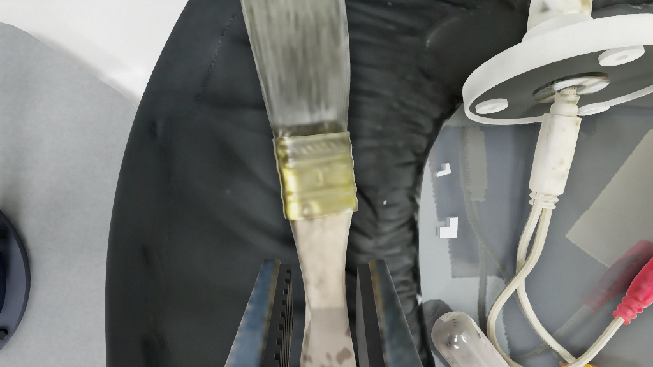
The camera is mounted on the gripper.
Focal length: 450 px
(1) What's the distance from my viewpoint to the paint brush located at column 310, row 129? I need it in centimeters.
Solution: Somewhere near 12.0 centimeters.
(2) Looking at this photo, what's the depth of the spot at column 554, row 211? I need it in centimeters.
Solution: About 18.1 centimeters.
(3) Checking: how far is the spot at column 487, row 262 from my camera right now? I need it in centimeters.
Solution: Maybe 17.4 centimeters.
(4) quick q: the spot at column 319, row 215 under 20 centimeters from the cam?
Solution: yes
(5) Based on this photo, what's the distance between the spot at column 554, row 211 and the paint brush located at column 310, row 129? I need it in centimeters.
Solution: approx 11.6 centimeters
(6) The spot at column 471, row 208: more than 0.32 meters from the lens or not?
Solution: no
